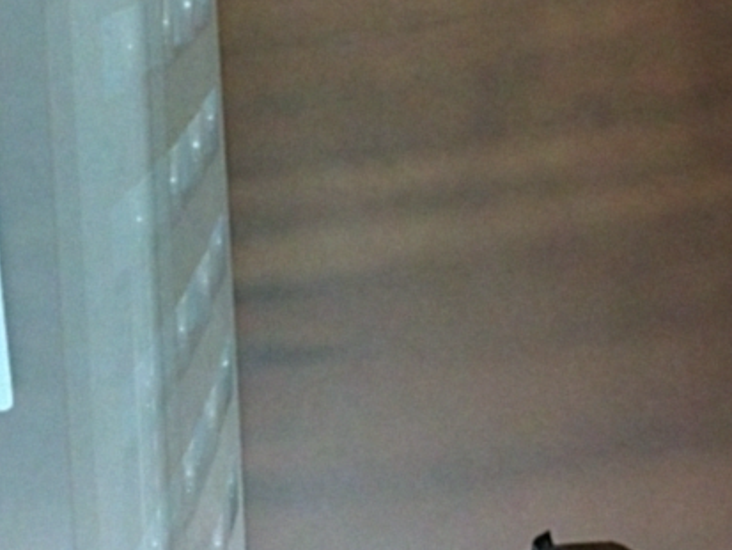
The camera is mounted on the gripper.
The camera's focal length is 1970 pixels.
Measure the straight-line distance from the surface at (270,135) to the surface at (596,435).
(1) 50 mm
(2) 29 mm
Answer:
(1)
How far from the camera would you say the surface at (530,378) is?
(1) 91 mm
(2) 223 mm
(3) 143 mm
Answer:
(2)
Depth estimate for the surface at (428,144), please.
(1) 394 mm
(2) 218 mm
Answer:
(2)
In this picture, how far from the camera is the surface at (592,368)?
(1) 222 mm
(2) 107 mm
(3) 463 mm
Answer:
(1)
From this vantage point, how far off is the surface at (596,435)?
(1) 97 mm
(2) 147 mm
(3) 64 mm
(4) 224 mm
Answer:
(4)
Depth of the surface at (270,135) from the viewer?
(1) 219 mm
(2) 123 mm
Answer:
(1)
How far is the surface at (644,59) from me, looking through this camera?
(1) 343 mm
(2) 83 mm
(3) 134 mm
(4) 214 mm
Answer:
(4)
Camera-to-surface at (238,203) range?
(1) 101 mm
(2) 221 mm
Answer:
(2)
